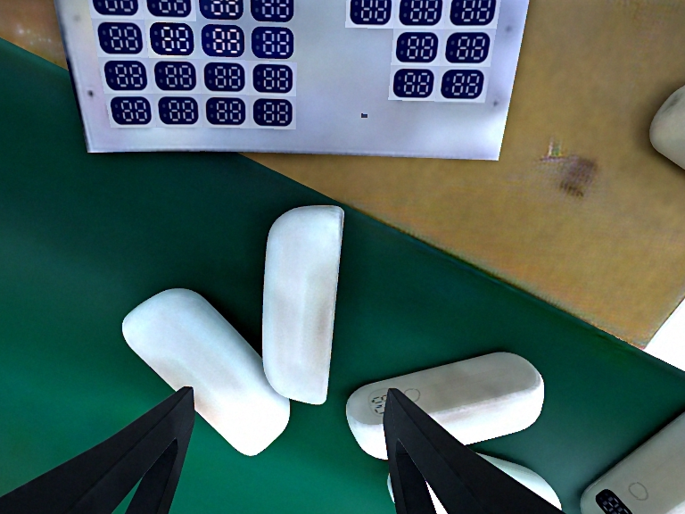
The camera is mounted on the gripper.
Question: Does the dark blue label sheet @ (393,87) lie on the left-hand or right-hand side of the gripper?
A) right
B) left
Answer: A

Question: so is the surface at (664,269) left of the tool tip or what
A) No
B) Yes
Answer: A

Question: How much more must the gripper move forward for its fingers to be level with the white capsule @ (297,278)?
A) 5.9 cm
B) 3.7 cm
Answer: A

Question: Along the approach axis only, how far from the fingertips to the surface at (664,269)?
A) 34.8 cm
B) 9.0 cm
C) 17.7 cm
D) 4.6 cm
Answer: B

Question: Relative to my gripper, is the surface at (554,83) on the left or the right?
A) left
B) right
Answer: B

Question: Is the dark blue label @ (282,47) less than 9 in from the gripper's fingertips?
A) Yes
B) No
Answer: A

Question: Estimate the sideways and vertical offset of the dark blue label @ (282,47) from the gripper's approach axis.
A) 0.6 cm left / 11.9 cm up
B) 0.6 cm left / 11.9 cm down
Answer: A

